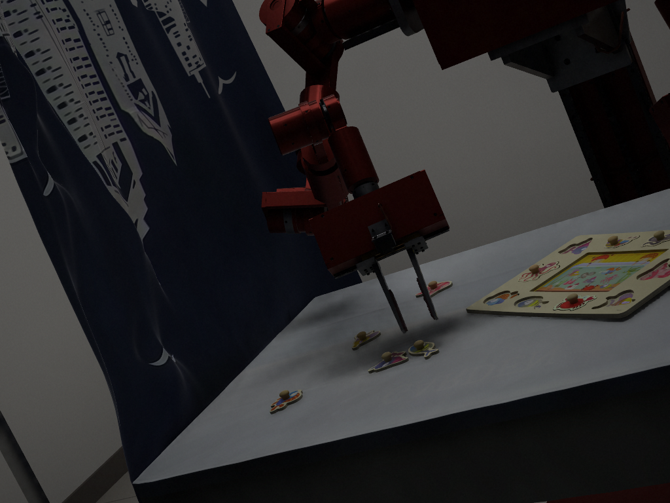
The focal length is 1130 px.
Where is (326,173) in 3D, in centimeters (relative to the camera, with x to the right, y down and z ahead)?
(-1.2, -10.9, 158.5)

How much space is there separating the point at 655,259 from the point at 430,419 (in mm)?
357

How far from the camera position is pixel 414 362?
138.8 cm

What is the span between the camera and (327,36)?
1828mm

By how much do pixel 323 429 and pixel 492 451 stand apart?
0.215m

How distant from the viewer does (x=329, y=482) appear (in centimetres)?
128.2

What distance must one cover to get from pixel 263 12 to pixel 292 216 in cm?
35.5

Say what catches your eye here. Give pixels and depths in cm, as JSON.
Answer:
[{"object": "wooden ocean puzzle board", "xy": [599, 268], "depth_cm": 141.5}]

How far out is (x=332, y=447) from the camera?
1.260 meters

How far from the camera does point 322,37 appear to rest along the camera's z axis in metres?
1.830

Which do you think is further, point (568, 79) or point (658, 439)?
point (568, 79)

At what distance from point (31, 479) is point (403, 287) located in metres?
0.641

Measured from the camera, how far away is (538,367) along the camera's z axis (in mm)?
1202

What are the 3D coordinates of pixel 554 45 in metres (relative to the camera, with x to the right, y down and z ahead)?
(0.361, -0.339, 1.857)

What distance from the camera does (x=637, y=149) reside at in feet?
6.342

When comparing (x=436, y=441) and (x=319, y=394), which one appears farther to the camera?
(x=319, y=394)

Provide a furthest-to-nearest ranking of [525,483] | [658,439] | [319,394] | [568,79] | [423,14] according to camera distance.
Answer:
1. [568,79]
2. [423,14]
3. [319,394]
4. [525,483]
5. [658,439]

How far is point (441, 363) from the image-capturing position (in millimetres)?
1341
